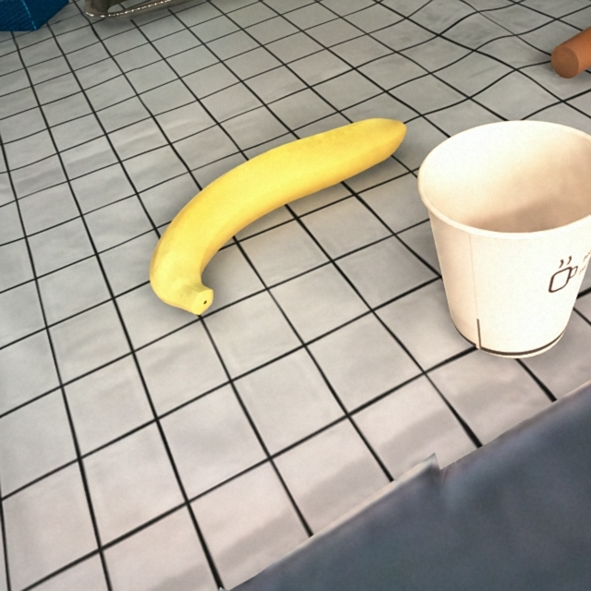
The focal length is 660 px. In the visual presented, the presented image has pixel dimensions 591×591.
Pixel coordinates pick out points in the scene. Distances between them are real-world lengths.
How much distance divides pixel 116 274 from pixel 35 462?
4.88 inches

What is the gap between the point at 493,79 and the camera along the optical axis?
0.46 m

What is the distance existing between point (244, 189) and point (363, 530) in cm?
20.5

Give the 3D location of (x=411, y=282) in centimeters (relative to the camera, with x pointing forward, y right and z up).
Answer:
(33.6, 5.9, 0.7)

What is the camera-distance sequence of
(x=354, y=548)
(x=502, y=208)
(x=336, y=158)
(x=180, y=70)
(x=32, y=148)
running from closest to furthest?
(x=354, y=548) → (x=502, y=208) → (x=336, y=158) → (x=32, y=148) → (x=180, y=70)

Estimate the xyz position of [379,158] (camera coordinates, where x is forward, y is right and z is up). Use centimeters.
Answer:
(40.9, 5.2, 8.5)

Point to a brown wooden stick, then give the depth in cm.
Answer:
[570, 51], 43.3 cm

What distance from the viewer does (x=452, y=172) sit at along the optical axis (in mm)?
287

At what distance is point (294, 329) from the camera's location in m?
0.33

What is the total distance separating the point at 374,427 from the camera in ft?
0.92

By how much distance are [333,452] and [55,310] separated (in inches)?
7.50

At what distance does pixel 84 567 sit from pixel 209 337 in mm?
120

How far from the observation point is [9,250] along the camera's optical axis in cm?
42.7

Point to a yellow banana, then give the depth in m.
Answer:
[172, 268], 0.345 m

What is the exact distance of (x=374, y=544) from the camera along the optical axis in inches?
9.75

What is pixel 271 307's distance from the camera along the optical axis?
344mm

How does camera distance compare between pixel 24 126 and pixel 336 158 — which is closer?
pixel 336 158

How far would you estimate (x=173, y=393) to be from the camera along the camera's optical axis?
0.32 metres

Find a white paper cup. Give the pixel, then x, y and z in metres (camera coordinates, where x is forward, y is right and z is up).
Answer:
[483, 193], at (0.300, 0.085, 0.046)

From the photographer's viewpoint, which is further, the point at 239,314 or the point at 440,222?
the point at 239,314
